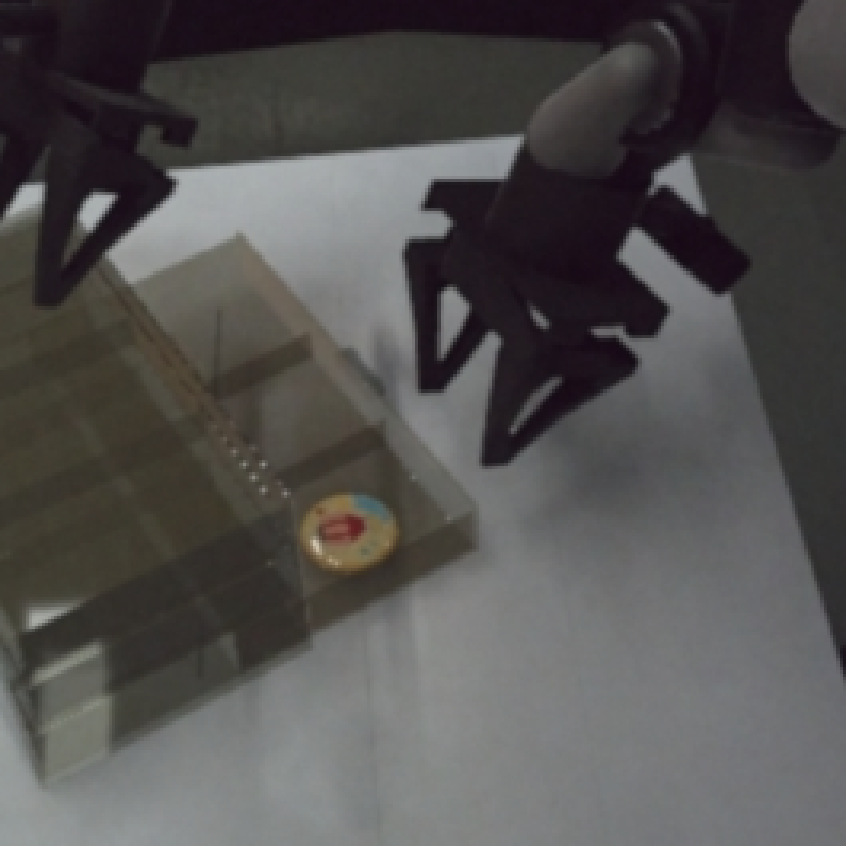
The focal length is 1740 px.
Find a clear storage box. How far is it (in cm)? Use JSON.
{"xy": [126, 604], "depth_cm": 68.2}
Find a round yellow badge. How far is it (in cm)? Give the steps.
Position in the image: (343, 528)
Endpoints: (307, 551), (389, 510)
Span in pixels = √((389 - 307)² + (551 - 510)²) = 92 px
True span ≈ 4.3 cm
Distance from the camera = focal length × true span / span in pixels = 1740 × 4.3 / 92 = 81.3 cm
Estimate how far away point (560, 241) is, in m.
0.707
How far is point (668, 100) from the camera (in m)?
0.641
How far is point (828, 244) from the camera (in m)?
1.716
